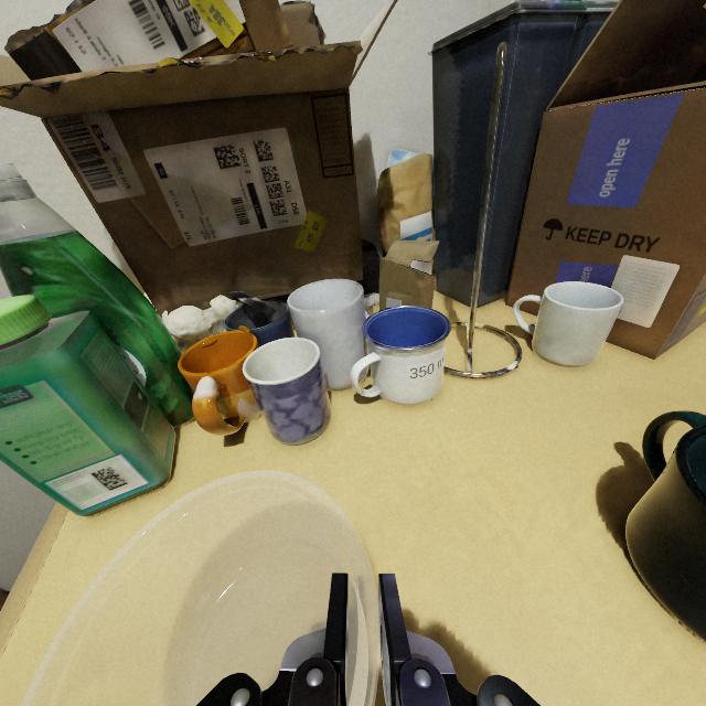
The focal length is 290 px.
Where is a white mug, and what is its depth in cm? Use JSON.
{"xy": [570, 316], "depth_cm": 33.1}
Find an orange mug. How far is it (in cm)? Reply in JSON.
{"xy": [221, 389], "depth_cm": 30.5}
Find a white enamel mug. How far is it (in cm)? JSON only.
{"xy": [402, 339], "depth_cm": 39.4}
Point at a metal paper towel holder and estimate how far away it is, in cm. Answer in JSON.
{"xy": [502, 47], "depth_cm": 23.5}
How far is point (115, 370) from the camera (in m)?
0.264
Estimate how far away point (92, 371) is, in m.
0.230
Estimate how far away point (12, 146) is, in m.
0.398
